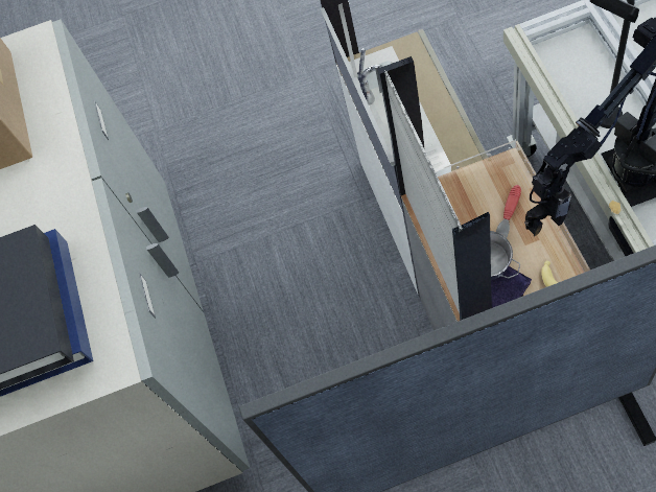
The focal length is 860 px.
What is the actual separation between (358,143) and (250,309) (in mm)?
535

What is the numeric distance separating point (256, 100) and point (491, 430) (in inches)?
51.03

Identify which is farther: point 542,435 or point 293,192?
point 293,192

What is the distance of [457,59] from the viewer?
2.63m

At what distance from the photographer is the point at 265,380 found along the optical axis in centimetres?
224.5

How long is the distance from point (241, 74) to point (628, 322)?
1.57 meters

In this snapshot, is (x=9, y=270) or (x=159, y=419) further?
(x=159, y=419)

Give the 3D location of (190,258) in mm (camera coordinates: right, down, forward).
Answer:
(-384, 36, 2457)

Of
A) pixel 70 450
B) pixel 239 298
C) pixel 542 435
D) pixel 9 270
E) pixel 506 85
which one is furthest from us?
pixel 506 85

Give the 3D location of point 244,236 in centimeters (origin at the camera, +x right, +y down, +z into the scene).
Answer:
(-23.3, -2.6, 246.1)

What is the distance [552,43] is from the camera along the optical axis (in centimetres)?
198.6

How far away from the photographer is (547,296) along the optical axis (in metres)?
1.37

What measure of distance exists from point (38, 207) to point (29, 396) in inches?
15.28

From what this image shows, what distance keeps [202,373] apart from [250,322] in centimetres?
38.1

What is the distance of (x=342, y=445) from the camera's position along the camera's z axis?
1.64 meters

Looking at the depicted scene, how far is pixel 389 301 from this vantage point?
90.15 inches

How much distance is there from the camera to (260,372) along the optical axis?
2259mm

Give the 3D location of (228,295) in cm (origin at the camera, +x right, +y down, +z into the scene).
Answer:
(-27.1, 13.5, 238.2)

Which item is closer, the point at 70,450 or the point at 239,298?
the point at 70,450

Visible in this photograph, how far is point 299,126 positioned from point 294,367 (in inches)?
29.94

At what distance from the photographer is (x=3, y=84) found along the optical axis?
1778mm

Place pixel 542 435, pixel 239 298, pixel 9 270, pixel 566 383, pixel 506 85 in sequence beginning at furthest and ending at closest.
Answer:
pixel 506 85 > pixel 239 298 > pixel 542 435 > pixel 566 383 > pixel 9 270

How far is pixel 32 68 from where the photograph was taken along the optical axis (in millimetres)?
1897
